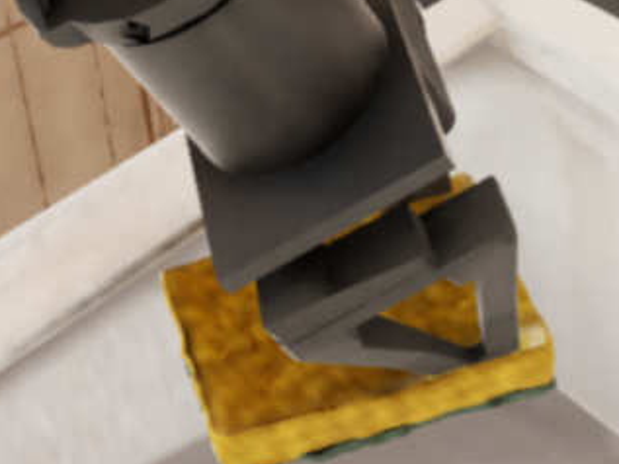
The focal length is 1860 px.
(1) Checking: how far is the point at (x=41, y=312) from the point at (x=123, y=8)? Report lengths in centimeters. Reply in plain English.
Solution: Just about 20.1 cm.
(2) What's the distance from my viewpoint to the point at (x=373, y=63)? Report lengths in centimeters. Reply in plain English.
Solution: The depth is 46.6 cm.
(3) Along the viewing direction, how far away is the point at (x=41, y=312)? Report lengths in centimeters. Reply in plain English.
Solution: Roughly 60.7 cm.
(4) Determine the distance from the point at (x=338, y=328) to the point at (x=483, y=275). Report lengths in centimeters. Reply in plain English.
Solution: 3.9 cm
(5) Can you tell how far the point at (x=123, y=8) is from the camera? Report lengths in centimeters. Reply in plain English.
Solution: 42.7 cm or so.
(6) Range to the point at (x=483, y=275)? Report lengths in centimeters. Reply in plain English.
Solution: Maybe 47.3 cm.
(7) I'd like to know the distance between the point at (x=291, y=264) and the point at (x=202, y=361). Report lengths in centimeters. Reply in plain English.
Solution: 7.2 cm or so.
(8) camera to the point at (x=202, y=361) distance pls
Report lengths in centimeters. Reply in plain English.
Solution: Roughly 53.4 cm.
